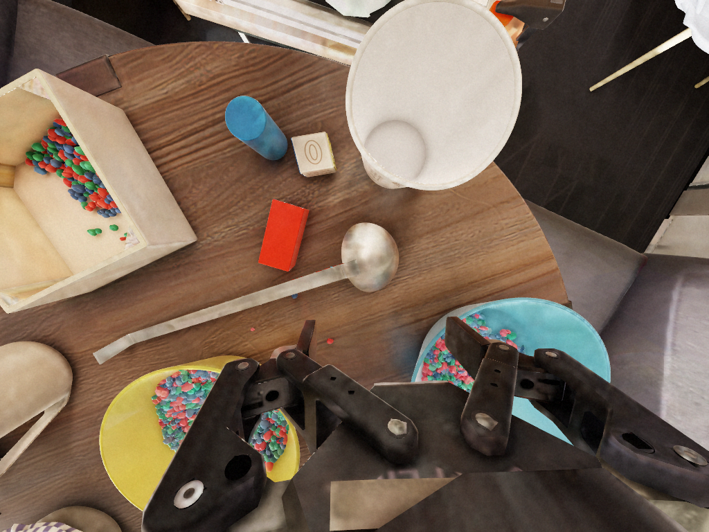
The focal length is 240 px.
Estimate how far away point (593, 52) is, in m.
1.126
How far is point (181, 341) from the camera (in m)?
0.263
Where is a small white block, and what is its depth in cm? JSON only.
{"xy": [312, 148], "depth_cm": 20.0}
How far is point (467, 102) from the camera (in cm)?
15.4
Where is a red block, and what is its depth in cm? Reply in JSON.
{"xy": [280, 231], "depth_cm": 21.3}
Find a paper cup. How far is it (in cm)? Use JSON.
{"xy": [467, 107], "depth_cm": 15.5}
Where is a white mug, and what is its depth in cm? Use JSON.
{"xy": [31, 386], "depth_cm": 22.9}
